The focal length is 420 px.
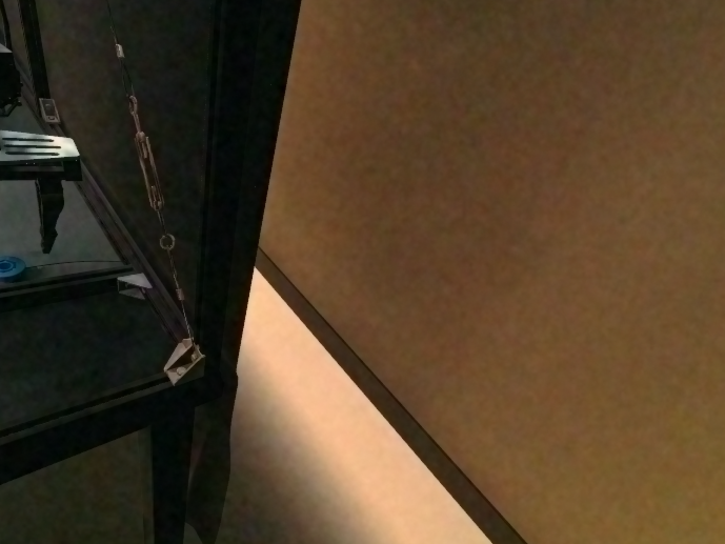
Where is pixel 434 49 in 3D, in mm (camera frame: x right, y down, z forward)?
(157, -500, 1047)

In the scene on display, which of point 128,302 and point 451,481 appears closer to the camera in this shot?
point 128,302

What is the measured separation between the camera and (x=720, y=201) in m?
0.723

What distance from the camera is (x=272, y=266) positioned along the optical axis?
1.731 m

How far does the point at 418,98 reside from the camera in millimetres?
1099

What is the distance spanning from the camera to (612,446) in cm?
88.9

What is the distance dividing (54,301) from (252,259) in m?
0.268

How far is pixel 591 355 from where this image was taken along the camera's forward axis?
0.893 metres

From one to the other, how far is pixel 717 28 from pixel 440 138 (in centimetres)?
50.1

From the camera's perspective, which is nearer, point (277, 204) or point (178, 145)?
point (178, 145)

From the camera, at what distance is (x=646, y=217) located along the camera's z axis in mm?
795

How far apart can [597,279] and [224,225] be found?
2.590 ft

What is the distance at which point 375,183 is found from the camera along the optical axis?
1250 mm

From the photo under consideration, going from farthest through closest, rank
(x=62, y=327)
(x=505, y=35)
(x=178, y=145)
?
(x=505, y=35) > (x=62, y=327) > (x=178, y=145)

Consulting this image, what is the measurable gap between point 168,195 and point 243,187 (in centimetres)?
15.1

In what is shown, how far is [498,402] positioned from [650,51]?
2.508ft

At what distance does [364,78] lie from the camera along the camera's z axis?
1.212m

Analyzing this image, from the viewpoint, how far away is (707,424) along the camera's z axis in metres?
0.769

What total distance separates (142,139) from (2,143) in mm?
138

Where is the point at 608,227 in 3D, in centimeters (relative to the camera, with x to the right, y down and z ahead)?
(45.6, -7.6, 84.0)

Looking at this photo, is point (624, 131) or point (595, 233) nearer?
point (624, 131)

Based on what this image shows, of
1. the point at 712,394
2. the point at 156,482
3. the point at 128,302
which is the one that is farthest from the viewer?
the point at 712,394

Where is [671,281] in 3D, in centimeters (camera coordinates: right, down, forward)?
(53.7, 2.3, 78.1)
